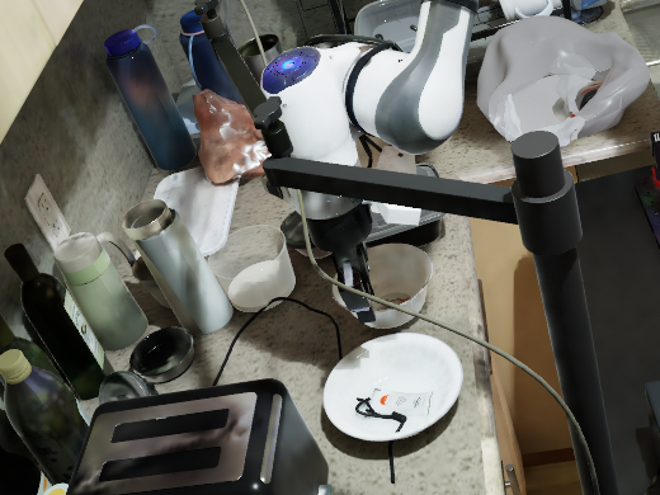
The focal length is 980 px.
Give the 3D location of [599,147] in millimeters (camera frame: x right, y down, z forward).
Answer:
(430, -159, 1569)

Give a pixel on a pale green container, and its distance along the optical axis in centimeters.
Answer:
(74, 263), 142.2 centimeters

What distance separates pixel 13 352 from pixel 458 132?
2.903 feet

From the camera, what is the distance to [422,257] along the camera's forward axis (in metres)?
1.382

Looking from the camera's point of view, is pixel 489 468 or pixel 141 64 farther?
pixel 141 64

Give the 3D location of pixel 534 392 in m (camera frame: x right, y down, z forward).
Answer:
(0.408, 0.289, 1.954)

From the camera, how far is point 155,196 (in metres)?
1.814

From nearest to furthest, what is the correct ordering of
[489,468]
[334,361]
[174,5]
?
[489,468] → [334,361] → [174,5]

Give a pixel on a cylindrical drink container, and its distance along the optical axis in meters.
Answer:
(201,310), 1.455 meters

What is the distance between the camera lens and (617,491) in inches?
35.52

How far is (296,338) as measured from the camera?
1.422m

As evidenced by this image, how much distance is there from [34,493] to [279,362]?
0.383 metres

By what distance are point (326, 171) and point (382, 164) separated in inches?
13.50

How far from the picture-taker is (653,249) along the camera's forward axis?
1.364 m

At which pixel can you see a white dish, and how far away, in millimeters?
(397, 354), 1297 millimeters

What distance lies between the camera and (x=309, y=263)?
1552mm

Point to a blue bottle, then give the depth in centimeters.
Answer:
[159, 132], 185.2 centimeters

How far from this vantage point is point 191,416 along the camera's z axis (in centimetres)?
109.3

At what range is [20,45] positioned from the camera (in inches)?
35.03

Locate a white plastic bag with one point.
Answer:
(522, 74)

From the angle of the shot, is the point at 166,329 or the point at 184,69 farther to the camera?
the point at 184,69

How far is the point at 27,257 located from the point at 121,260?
0.408 meters
